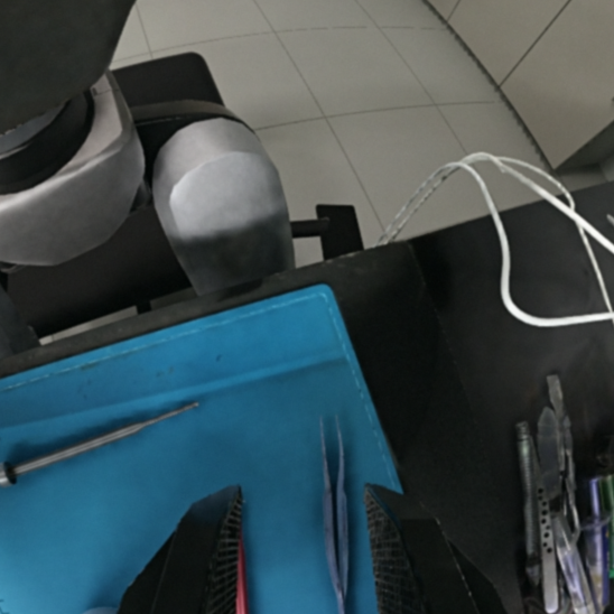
1. the depth at the spot at (x=143, y=556)? (Unit: centimetres)
approximately 16.2 centimetres
2. what depth is the chair armrest at (x=338, y=239) at
(Unit: centimetres)
approximately 53.3 centimetres
3. How far is the chair armrest at (x=338, y=239) from the tweezers at (x=327, y=517)? (Unit: centimetres)
approximately 40.3 centimetres
4. Based on this photo, what's the distance between the spot at (x=143, y=556) and the spot at (x=2, y=5)? (Unit: centimetres)
approximately 22.3 centimetres
5. Is the camera more than 7.6 centimetres away from the tweezers at (x=327, y=517)? Reply YES or NO.
YES
